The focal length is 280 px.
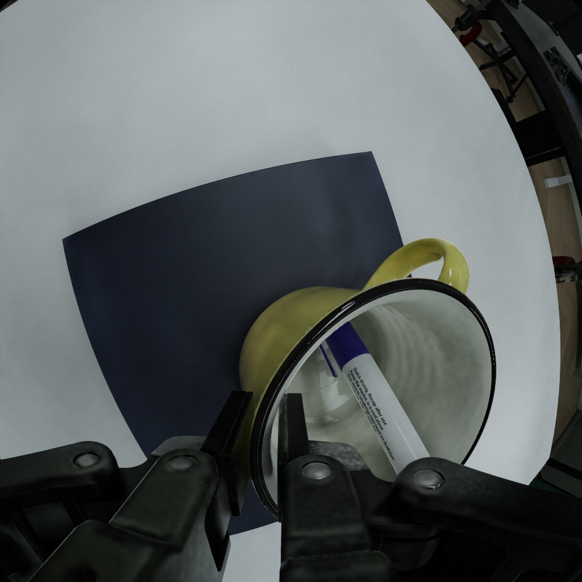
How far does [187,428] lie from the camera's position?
144 millimetres

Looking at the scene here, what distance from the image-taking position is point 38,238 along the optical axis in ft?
0.499

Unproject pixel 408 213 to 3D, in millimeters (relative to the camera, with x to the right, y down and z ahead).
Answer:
(105, -69, 228)

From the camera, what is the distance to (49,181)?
0.152 meters

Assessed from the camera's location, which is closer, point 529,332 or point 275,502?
point 275,502

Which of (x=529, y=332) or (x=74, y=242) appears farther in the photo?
(x=529, y=332)

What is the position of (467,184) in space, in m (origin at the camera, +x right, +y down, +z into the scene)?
(0.194, -0.117, 0.249)

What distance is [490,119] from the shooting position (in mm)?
267

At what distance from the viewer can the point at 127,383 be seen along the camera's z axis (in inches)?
5.33

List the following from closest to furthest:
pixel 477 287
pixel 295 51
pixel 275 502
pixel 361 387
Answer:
pixel 275 502, pixel 361 387, pixel 295 51, pixel 477 287

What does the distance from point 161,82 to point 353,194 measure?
18.8cm

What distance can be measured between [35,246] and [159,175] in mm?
118

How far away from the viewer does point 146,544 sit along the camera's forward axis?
0.018 m

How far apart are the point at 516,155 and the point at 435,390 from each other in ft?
1.305

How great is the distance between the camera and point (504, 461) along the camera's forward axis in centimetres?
29.9

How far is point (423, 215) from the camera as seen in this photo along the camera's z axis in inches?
9.13

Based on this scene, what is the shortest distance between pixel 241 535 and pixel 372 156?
35.0 centimetres

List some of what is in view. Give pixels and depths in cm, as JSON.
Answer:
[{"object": "white marker", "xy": [393, 431], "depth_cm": 9.2}]
